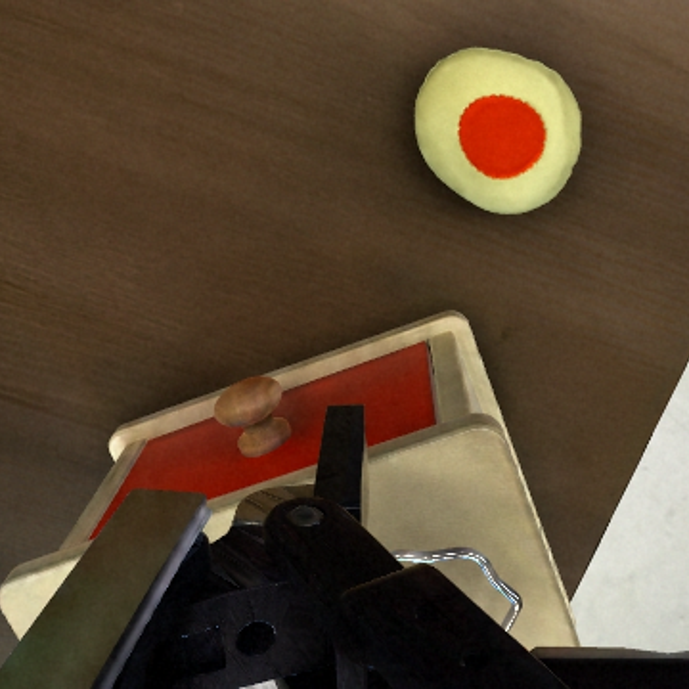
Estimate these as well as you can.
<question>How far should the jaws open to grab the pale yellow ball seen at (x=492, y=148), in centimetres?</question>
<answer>around 5.6 cm</answer>
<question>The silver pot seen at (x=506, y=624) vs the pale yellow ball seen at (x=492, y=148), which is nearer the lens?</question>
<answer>the silver pot</answer>
